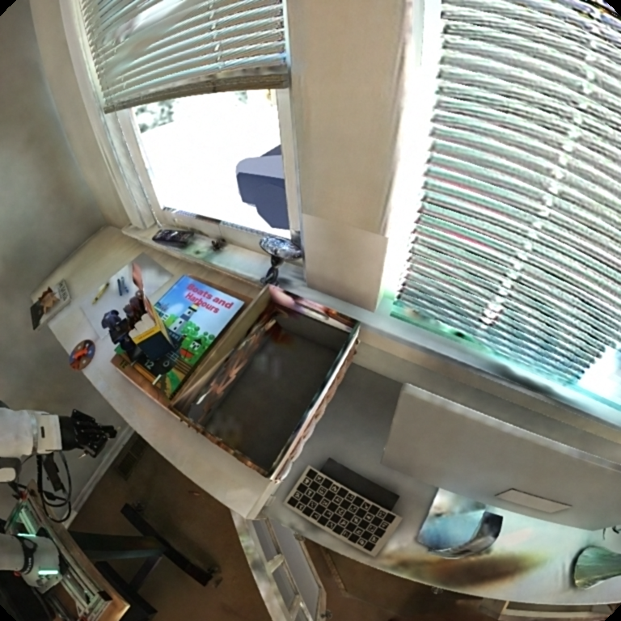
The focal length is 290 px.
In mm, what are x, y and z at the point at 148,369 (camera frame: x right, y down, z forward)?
(-327, 118, 525)

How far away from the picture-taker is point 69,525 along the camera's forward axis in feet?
3.48

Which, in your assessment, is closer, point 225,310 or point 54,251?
point 225,310

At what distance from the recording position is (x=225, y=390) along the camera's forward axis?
53.6 cm

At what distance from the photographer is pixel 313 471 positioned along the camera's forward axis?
1.972 feet

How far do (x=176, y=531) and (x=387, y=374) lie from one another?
142.9 centimetres

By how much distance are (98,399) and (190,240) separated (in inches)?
46.57

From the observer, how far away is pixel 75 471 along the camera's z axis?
1.16 m

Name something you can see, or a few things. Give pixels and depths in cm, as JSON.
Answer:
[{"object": "metal ornament", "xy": [279, 250], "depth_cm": 60.4}, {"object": "picture book", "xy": [194, 300], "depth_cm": 63.4}, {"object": "chequered board", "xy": [333, 515], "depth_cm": 54.9}, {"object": "crayon box", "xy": [151, 345], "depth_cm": 50.7}, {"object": "monitor", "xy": [438, 456], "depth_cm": 38.9}, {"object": "black remote", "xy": [162, 235], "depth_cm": 76.3}]

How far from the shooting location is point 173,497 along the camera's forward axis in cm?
128.4

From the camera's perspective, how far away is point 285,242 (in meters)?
0.62

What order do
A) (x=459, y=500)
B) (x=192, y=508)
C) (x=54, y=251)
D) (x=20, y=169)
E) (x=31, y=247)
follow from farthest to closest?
(x=192, y=508), (x=54, y=251), (x=31, y=247), (x=20, y=169), (x=459, y=500)

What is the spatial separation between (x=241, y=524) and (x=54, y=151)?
1324mm

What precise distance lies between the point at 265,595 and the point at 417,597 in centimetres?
119.4

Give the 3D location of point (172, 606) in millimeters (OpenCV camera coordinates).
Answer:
(-727, 1562, 860)

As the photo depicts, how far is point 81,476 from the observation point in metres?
1.20

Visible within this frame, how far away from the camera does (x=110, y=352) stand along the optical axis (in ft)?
2.06

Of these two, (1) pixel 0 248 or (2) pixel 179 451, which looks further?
(1) pixel 0 248
